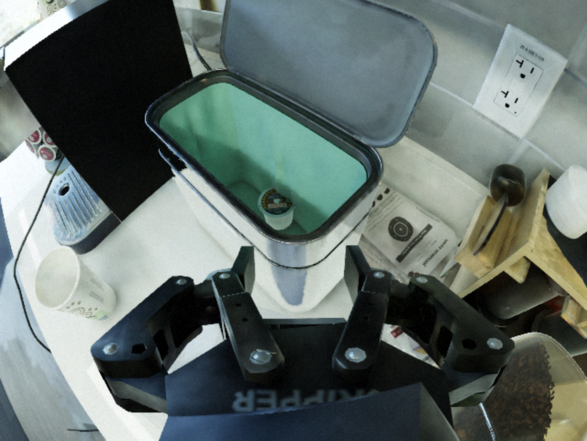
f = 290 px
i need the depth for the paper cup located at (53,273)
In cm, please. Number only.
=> 30.9
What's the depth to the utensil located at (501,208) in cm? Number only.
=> 24.2
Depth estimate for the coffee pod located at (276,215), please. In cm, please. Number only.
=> 36.9
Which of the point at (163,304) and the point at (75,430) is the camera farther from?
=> point at (75,430)
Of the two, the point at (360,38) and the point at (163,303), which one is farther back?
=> point at (360,38)
